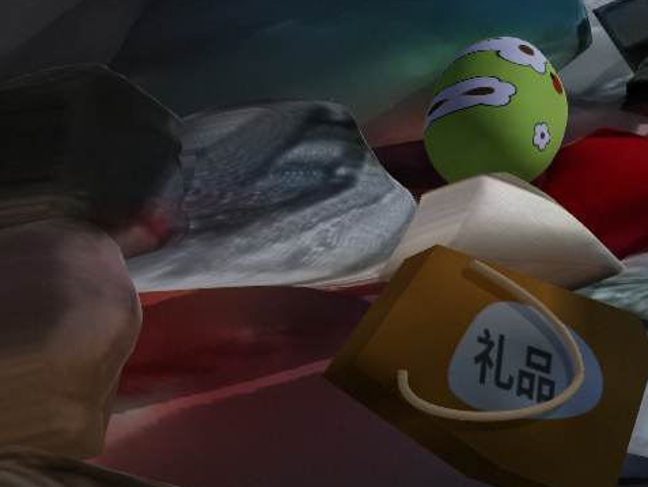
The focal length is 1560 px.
Operator: how far away is the ochre gift bag at (496, 367) from the dark clothes at (36, 158)
I need it in mm. Format: JSON
Robot: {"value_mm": 375}
Operator: Give the 3D distance separating pixel (116, 63) and pixel (564, 33). I need it in mm. Format: JSON
Robot: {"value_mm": 378}
Operator: Where along the depth axis is the dark clothes at (36, 158), counting from the camera in mm? Format: JSON
Robot: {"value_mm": 1154}
Operator: How far is it from pixel (527, 387) over to pixel (443, 301) in mm? Format: JSON
Robot: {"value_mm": 85}
Operator: Pixel (136, 161) to pixel (510, 71), how far in mm? Format: JSON
Robot: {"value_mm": 301}
Operator: How far into the scene is the ochre gift bag at (496, 367), counting from the camera in mm? Format: JSON
Robot: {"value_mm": 1043}
Operator: How far away does pixel (443, 301) sit from the point where this was shot in mm? Format: JSON
Robot: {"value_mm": 1034}
